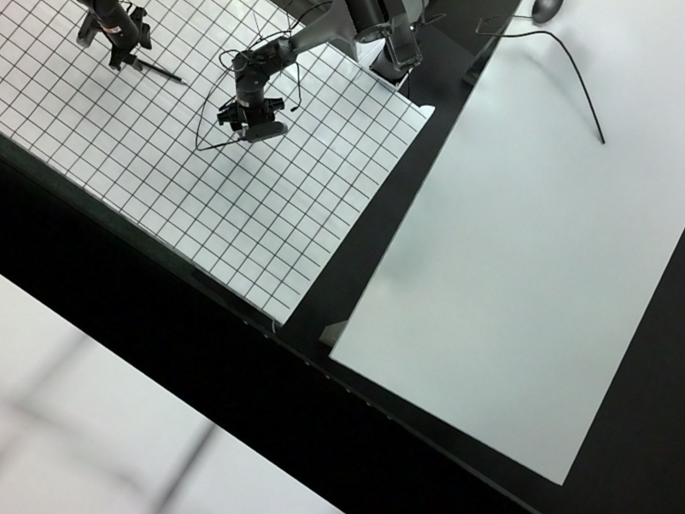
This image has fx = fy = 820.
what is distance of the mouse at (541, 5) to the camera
195 cm

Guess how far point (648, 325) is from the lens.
273 cm

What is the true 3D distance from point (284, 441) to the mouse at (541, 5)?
144 cm

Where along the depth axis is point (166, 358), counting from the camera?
248 cm

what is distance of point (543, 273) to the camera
190 cm

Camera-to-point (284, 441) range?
250 cm

